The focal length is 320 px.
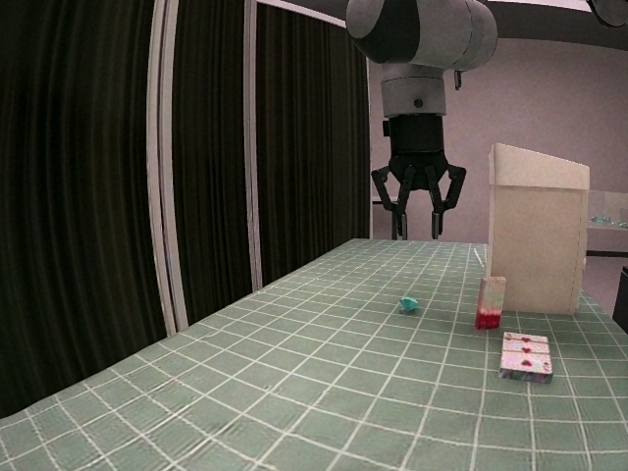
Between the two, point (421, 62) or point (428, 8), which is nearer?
point (428, 8)

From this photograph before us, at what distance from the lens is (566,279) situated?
0.372 meters

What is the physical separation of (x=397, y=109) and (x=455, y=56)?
108 millimetres

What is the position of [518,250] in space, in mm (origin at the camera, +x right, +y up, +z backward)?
(298, -22, -406)

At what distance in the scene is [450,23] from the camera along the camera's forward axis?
248 mm

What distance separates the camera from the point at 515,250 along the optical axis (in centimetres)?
40.9

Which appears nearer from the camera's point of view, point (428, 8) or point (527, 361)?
point (428, 8)

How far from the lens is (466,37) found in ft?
0.863

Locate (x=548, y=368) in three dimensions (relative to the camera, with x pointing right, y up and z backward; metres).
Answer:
(0.234, -0.133, -0.245)

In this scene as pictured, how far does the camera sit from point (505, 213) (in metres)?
0.409

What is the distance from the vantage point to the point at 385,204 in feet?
1.433

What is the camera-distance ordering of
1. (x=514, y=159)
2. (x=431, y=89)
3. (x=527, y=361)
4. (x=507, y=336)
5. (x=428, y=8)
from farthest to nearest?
(x=514, y=159) > (x=431, y=89) > (x=507, y=336) > (x=527, y=361) > (x=428, y=8)

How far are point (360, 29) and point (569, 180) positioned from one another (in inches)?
13.73

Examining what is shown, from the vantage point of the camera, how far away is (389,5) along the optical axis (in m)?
0.230

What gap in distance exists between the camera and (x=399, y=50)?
0.262 m

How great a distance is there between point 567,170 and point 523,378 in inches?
11.59

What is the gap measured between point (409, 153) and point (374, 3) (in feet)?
0.701
